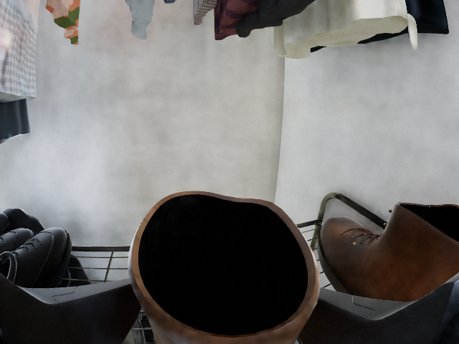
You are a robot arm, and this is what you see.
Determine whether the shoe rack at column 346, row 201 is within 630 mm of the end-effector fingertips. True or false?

true

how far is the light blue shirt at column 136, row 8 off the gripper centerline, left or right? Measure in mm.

141 to the left

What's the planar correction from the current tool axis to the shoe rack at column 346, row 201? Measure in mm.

236 to the right; 28 up

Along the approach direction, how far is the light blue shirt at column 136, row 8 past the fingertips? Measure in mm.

109

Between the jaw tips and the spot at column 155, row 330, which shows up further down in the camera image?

the spot at column 155, row 330

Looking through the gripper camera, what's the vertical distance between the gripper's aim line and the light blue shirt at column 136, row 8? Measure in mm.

333 up

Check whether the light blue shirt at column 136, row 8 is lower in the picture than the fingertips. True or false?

false

